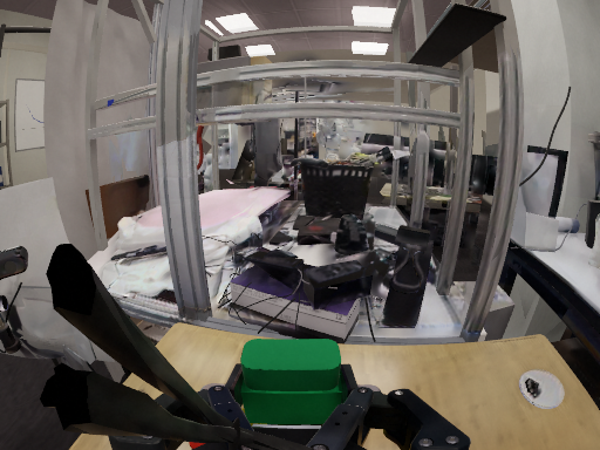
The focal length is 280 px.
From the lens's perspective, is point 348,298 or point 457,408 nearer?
point 457,408

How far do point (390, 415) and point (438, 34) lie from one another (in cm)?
63.7

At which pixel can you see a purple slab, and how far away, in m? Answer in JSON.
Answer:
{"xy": [252, 275], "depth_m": 0.639}

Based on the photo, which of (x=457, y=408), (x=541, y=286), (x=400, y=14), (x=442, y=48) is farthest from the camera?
(x=400, y=14)

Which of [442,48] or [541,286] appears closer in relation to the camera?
[442,48]

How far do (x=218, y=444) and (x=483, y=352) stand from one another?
0.488 metres

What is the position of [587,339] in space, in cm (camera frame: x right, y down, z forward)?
(62.9, 25.0, 33.2)

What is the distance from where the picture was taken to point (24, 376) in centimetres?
85.3

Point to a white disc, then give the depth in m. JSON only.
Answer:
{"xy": [551, 386], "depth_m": 0.260}

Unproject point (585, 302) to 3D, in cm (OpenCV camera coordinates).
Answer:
(61.6, 16.8, 35.4)

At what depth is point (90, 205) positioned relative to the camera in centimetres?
88.2

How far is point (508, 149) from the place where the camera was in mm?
370

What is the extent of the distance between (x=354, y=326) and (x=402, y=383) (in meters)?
0.239

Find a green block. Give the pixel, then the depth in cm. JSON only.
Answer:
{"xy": [313, 389], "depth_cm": 14.7}

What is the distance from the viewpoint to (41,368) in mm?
966

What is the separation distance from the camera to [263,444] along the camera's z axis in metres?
0.048

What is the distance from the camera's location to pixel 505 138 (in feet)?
1.223

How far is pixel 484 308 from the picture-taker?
0.457 meters

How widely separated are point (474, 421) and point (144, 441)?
392 millimetres

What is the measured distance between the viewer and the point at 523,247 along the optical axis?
2.190 feet
